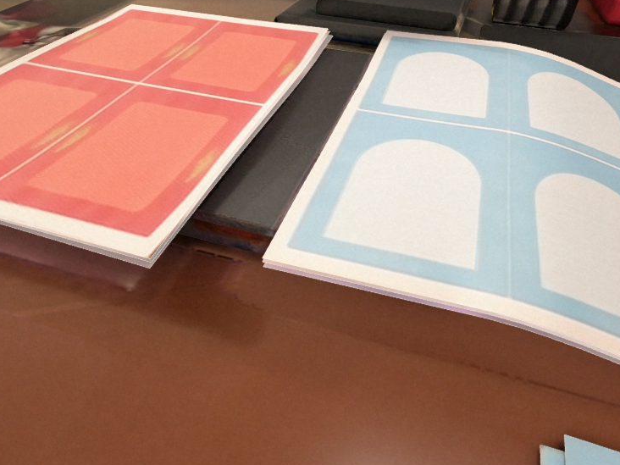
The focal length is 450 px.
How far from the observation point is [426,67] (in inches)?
13.82

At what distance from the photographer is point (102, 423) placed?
0.180 metres

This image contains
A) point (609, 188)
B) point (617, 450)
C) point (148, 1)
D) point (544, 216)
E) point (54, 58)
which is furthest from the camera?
point (148, 1)

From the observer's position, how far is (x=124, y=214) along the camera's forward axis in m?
0.221

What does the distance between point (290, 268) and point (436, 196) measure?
0.090 m

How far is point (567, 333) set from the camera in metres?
0.176

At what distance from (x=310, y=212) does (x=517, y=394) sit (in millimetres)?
123

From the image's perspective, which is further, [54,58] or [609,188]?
[54,58]

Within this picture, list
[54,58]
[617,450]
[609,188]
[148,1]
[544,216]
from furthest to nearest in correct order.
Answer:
[148,1] → [54,58] → [609,188] → [544,216] → [617,450]

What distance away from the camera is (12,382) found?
0.193 meters

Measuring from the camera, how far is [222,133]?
0.277m

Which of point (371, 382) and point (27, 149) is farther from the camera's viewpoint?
point (27, 149)

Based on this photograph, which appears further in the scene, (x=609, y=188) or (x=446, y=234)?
(x=609, y=188)

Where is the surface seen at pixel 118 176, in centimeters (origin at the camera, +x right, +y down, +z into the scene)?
(-10.4, -3.0, 24.3)

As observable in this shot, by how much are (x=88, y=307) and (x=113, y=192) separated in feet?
0.194

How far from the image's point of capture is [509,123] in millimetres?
289

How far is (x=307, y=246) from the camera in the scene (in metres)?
0.207

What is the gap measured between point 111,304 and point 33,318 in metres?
0.036

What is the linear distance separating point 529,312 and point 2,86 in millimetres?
359

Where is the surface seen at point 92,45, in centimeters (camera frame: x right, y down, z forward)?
(-18.1, -15.6, 37.3)

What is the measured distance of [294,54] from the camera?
369 millimetres

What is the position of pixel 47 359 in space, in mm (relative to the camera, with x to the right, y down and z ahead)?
(-117, 57, 201)

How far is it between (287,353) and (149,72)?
0.814ft
